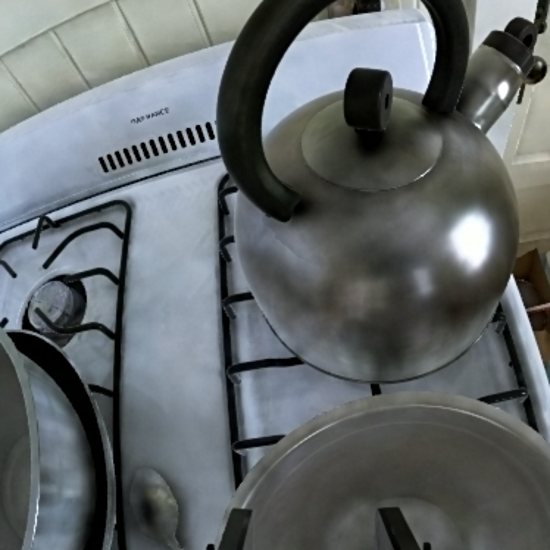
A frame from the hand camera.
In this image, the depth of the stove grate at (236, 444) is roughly 0.28 m.
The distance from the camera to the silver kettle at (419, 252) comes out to 0.19 m.
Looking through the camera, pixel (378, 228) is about 0.19 m away.
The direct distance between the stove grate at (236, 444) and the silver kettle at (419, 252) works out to 0.18 m.
